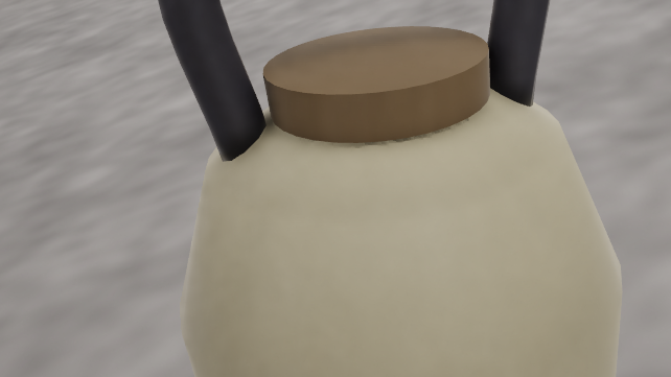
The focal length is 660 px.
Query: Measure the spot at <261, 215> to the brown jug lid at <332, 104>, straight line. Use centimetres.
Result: Around 3.7 cm.
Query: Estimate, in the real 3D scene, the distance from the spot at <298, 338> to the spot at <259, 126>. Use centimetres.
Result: Around 6.8 cm.
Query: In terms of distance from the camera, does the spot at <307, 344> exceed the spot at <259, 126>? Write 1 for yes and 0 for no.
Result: 0
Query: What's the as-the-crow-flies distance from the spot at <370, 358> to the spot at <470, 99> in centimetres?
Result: Around 7.9 cm.
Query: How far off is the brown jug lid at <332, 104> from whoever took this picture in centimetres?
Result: Around 18.4 cm.
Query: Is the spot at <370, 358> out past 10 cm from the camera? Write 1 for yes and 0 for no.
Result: 1
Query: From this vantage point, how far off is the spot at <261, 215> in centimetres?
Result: Around 18.7 cm.
